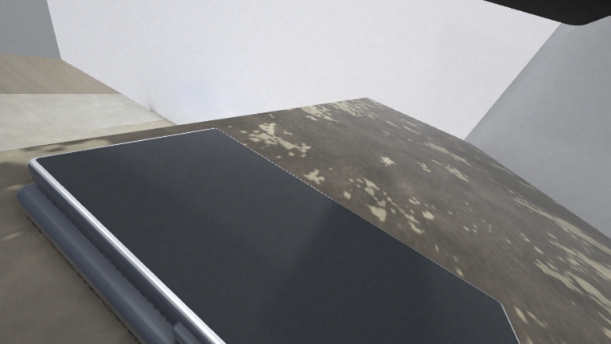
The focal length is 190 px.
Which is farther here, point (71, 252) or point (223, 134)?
point (223, 134)

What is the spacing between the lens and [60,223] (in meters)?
0.058

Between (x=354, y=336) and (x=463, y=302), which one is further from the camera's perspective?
(x=463, y=302)

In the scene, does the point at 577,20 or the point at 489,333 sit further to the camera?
the point at 577,20

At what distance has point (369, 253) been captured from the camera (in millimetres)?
79

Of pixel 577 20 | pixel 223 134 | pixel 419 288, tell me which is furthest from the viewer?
pixel 577 20

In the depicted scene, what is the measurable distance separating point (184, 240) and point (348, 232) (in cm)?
6.1

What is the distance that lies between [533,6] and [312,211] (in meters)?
1.212

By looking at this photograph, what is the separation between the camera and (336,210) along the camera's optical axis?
0.095m

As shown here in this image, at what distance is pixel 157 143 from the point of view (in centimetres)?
8.9

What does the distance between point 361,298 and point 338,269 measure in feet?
0.035

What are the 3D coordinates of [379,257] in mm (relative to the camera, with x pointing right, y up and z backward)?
(30, -35, -79)

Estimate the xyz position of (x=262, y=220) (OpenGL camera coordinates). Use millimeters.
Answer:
(-16, -18, -74)

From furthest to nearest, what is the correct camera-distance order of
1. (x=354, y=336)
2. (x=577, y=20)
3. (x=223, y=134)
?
(x=577, y=20), (x=223, y=134), (x=354, y=336)

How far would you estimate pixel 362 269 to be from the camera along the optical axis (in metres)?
0.071

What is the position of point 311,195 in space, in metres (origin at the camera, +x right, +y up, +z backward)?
(0.003, -0.012, -0.098)

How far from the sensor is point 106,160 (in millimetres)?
71

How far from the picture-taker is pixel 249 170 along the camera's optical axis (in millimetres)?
97

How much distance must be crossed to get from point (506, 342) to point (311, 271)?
7.3 cm

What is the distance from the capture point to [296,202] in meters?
0.089

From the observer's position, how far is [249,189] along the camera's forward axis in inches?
3.38

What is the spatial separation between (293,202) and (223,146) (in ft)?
0.170

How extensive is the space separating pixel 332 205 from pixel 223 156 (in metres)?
0.061
